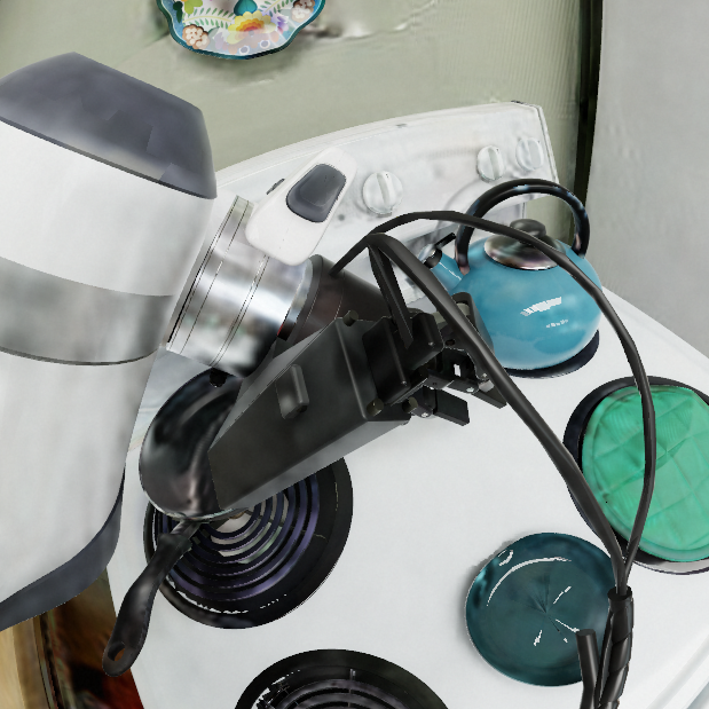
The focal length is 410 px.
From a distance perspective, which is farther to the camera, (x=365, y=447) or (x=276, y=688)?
(x=365, y=447)

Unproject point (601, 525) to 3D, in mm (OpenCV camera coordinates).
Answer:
(74, 51, 98)

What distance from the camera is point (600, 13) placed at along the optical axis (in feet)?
1.65

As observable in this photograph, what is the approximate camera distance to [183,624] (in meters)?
0.30

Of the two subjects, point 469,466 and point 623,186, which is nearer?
point 469,466

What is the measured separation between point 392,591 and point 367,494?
98 millimetres

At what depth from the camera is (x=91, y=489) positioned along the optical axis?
10.3 centimetres

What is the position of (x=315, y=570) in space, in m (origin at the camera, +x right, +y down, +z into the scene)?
(-0.040, 0.185, 0.318)

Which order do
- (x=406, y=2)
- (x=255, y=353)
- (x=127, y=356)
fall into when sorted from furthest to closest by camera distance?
(x=406, y=2) → (x=255, y=353) → (x=127, y=356)

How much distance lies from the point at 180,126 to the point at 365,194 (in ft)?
1.18

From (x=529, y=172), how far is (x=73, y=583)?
62.2 centimetres

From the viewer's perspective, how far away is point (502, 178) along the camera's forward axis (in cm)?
48.7

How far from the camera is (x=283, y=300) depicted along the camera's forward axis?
0.18m

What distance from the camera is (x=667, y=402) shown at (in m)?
0.33

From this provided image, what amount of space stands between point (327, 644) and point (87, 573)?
9.28 inches

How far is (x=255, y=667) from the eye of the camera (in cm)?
26.3

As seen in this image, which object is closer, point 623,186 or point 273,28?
point 273,28

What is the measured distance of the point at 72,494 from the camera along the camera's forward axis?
0.314ft

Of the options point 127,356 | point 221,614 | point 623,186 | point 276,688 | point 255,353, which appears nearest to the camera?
point 127,356

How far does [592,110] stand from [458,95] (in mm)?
345

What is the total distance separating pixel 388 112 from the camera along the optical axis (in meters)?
0.54

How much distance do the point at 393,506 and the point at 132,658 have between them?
26.3 centimetres

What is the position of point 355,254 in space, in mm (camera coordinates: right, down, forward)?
(0, -49, 197)
